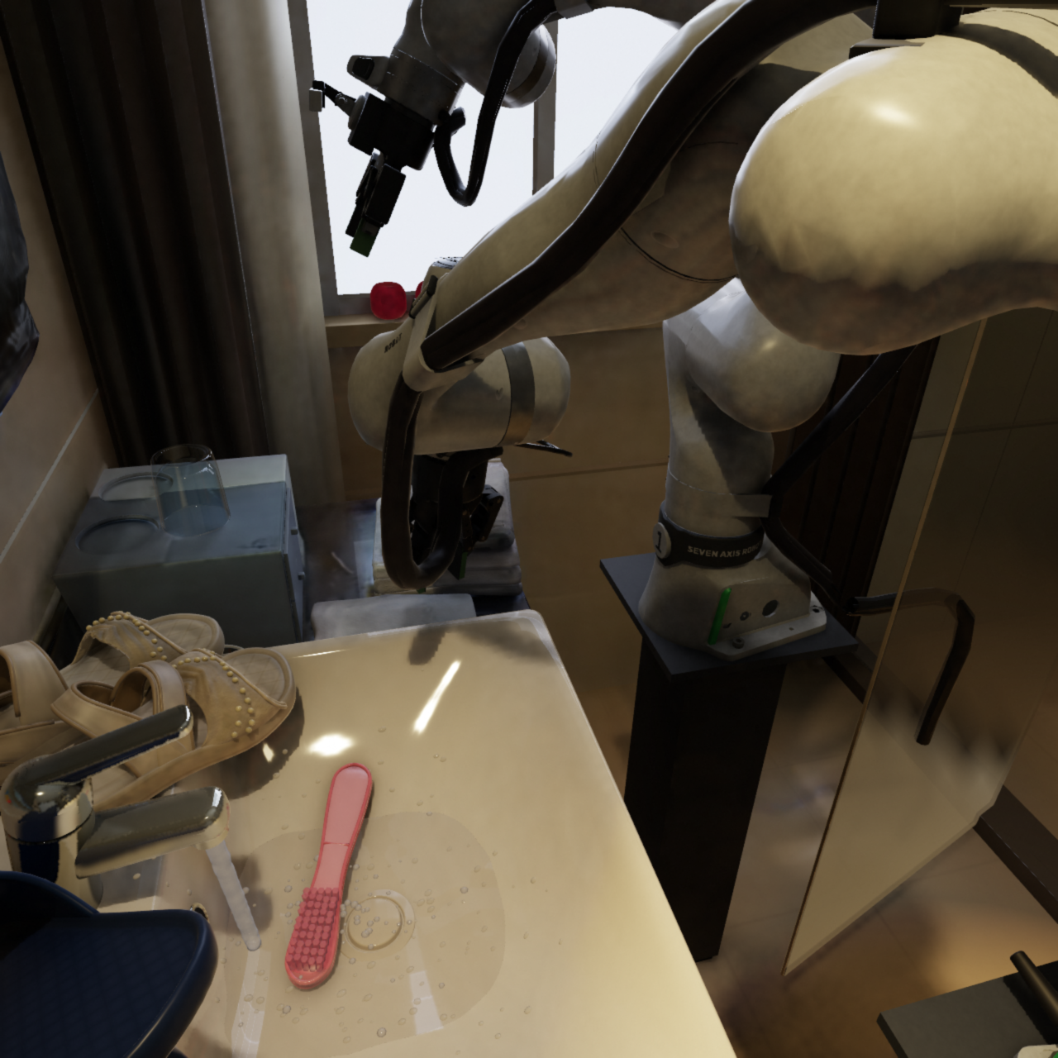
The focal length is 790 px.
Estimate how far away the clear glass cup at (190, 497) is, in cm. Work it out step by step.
Actual span: about 10.4 cm
Opposite edges: (180, 444), (198, 535)
Span in pixels = sqrt((198 - 180)^2 + (535 - 444)^2) = 93 px
Depth = focal length * actual span / span in pixels = 790 * 10.4 / 93 = 88.3 cm
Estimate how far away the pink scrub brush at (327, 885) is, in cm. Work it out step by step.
Actual span: about 16.6 cm
Opposite edges: (304, 973), (360, 763)
Span in pixels = sqrt((360 - 304)^2 + (973 - 763)^2) = 217 px
Depth = focal length * actual span / span in pixels = 790 * 16.6 / 217 = 60.4 cm
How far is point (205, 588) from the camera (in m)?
0.850
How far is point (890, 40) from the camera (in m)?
0.274
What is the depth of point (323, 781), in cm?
67.2
